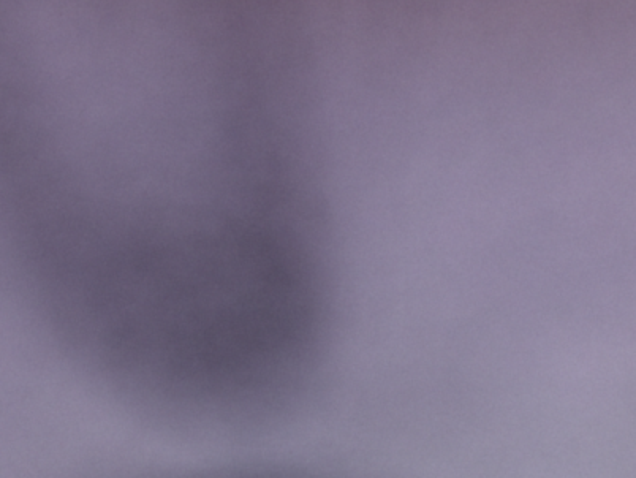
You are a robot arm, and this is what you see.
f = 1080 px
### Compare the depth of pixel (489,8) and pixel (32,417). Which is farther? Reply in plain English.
Of pixel (489,8) and pixel (32,417), the more distant from the viewpoint is pixel (32,417).

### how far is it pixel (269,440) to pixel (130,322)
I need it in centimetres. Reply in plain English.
Straight-line distance, pixel (269,440) to pixel (130,322): 2.0 cm.

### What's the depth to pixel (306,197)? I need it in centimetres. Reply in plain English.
As far as I can tell, pixel (306,197) is 10.4 cm from the camera.

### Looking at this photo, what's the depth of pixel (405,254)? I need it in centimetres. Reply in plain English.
Pixel (405,254) is at a depth of 10.6 cm.

